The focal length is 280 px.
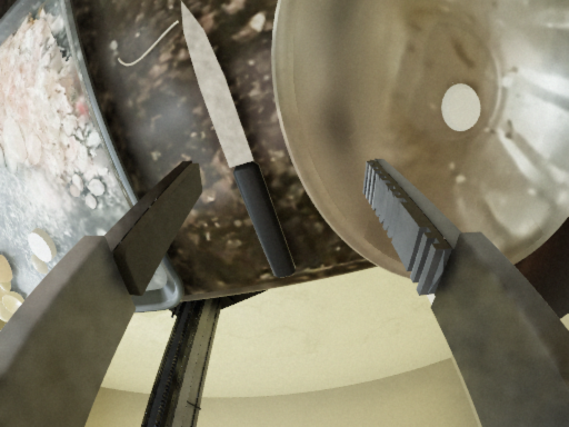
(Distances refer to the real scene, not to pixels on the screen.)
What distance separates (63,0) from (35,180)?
16.6 cm

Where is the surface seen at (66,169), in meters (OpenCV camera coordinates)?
(-0.187, -0.038, 0.183)

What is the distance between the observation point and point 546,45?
0.106 m

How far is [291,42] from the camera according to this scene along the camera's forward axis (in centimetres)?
9.3

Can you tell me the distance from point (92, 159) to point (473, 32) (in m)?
0.305

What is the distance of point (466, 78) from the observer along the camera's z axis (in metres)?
0.151

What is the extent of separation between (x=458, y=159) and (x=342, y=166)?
110 mm

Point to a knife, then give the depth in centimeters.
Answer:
(219, 96), 16.3 centimeters

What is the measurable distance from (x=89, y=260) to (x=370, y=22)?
16.5cm

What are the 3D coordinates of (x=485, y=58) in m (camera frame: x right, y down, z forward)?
(0.147, -0.114, 0.142)

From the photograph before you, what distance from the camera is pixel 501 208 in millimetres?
160

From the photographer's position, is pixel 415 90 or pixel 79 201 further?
pixel 79 201

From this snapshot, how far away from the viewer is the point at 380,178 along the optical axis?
7.7 centimetres

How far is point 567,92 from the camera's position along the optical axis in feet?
0.367

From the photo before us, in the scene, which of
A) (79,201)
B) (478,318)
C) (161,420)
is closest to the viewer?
(478,318)

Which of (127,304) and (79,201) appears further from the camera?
(79,201)

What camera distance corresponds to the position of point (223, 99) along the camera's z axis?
16.5cm

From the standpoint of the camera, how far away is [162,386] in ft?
2.320
